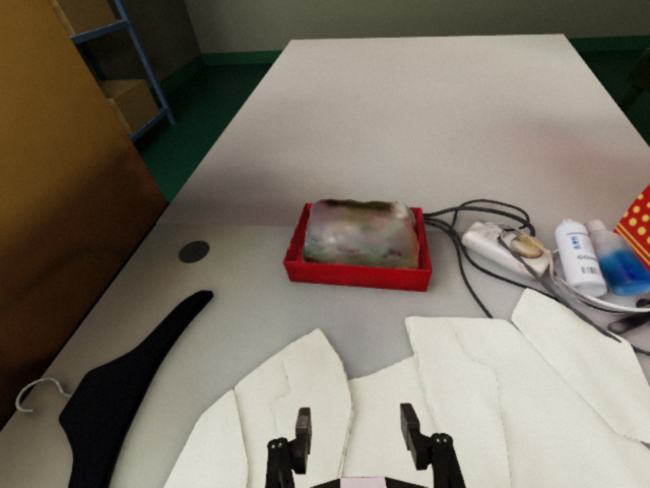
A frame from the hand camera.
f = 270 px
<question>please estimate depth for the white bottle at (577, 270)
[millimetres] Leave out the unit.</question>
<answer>380</answer>
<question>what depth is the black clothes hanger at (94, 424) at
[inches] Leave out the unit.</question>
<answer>11.9</answer>
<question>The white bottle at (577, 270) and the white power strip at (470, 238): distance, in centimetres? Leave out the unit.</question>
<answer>13.9</answer>
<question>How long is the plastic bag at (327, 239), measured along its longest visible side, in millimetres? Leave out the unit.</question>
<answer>166</answer>
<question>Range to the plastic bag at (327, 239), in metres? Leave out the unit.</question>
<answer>0.398</answer>
